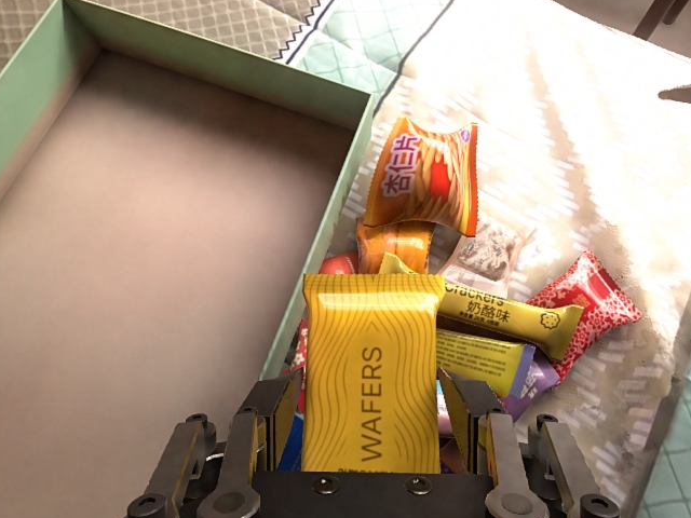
Prompt: Does the red floral packet @ (590, 273) sit on the left-hand side of the gripper in this picture? Answer in JSON.
Response: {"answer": false}

Prompt: Along the gripper's pointing direction, how far is the fingertip plane from the red floral packet @ (590, 273), in millimeters? Answer in JSON.
Response: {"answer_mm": 95}

